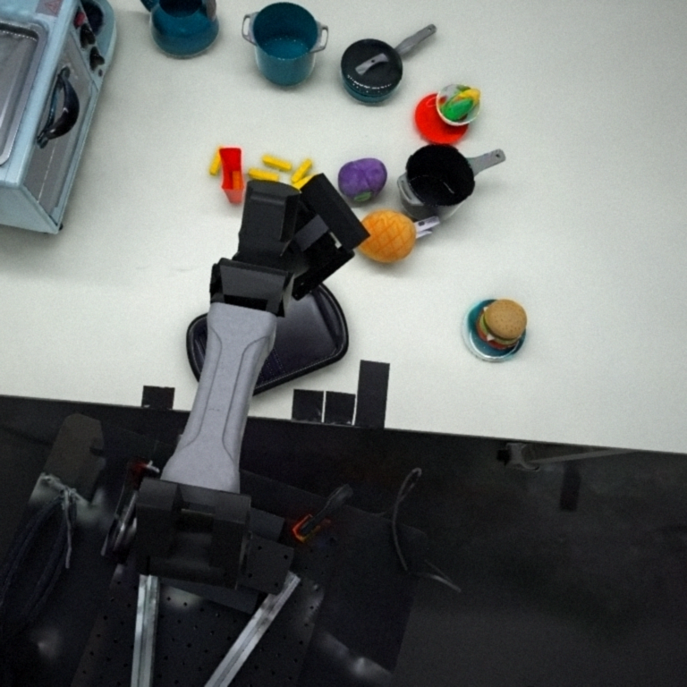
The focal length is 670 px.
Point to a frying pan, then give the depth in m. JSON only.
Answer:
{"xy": [411, 38], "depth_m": 1.222}

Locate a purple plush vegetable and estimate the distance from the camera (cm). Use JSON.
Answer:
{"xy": [363, 173], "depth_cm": 111.6}

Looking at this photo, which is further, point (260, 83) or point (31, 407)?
point (31, 407)

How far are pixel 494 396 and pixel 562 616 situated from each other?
997mm

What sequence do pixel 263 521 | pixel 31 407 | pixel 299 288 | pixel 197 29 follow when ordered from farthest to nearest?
pixel 31 407
pixel 197 29
pixel 263 521
pixel 299 288

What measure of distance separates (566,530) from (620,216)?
0.99 m

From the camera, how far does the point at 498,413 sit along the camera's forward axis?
110.6 centimetres

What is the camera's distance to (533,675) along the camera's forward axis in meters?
1.75

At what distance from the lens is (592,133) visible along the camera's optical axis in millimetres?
1244

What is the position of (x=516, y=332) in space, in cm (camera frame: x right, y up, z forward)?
(27.6, 1.8, 106.9)

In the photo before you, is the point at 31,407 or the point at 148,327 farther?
the point at 31,407

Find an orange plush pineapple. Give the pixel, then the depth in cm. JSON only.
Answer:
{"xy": [391, 224], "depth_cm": 107.6}

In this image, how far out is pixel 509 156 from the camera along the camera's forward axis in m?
1.22

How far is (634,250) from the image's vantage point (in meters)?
1.20

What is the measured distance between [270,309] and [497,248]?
25.23 inches

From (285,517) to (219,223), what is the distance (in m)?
0.50

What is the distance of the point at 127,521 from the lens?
96.9 cm

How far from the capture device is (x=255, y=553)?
972 mm

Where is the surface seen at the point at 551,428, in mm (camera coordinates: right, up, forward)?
(343, -141, 1108)

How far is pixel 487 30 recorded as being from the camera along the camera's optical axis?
1.27 meters

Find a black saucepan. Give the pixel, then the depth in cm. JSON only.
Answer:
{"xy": [438, 187], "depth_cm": 118.8}
